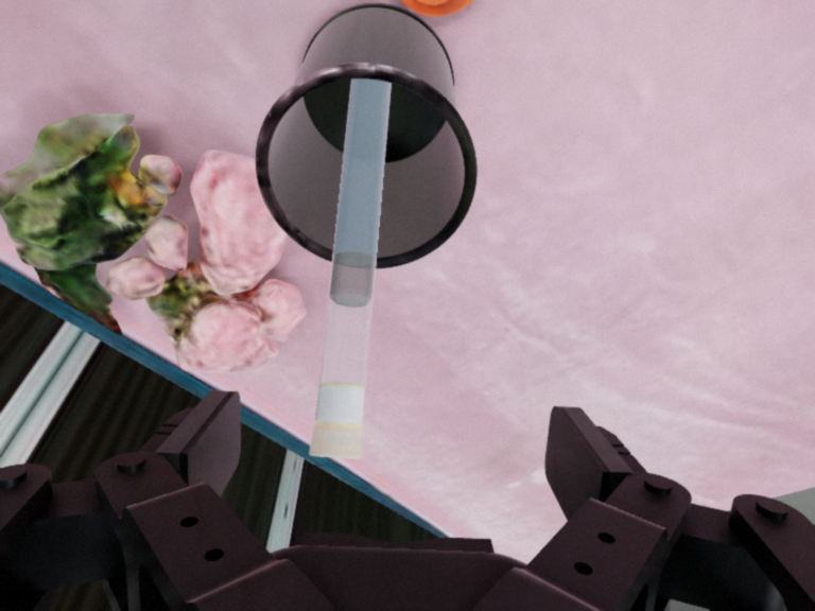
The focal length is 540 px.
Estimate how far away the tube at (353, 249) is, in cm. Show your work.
Physical size ≈ 1.9 cm
Opposite edges: (333, 248), (377, 252)
Apparent size = √((377 − 333)² + (252 − 248)²) = 44 px
Depth = focal length × physical size / apparent size = 540 × 1.9 / 44 = 23.3 cm
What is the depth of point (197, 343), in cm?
35.0
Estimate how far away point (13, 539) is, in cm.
8.5
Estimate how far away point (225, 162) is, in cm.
26.3
